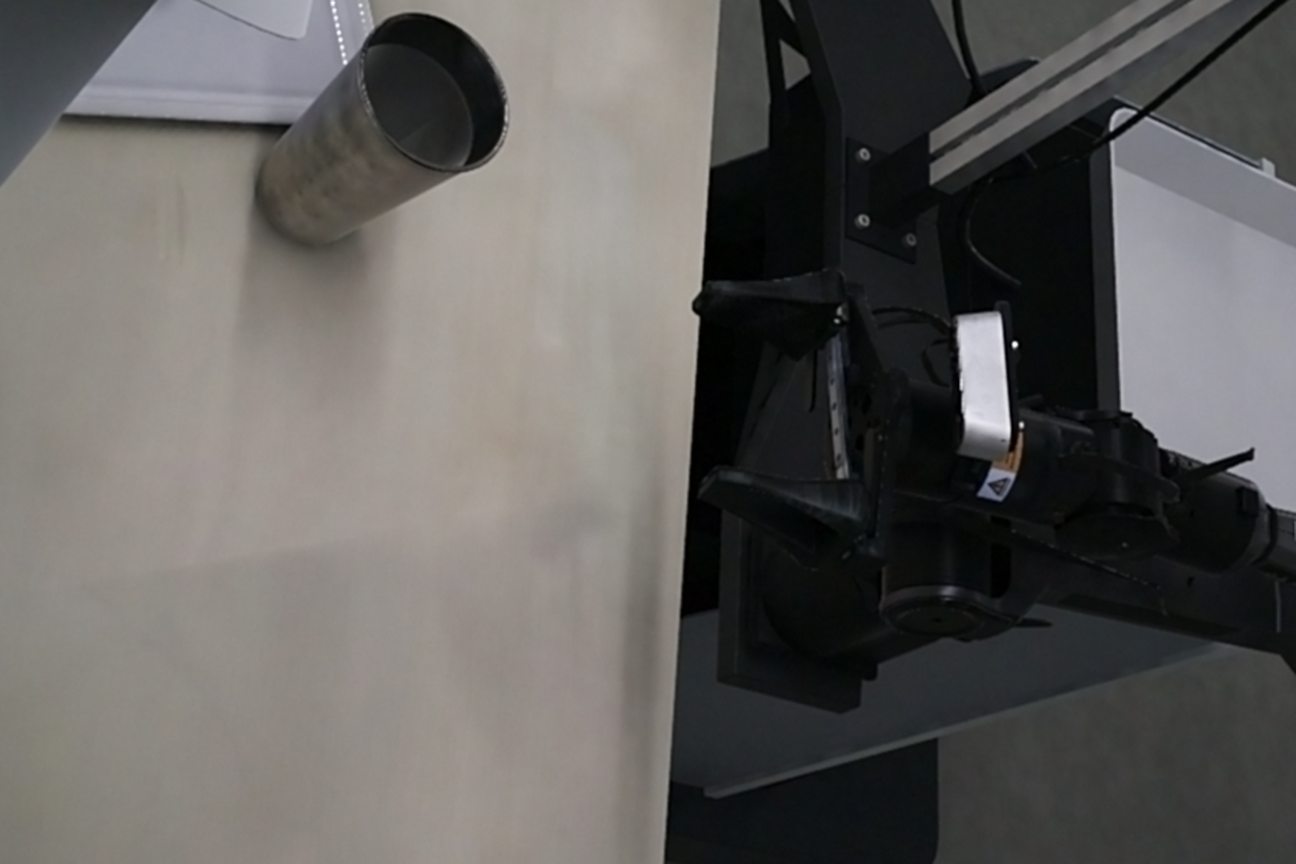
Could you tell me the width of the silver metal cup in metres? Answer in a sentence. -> The true width of the silver metal cup is 0.08 meters.
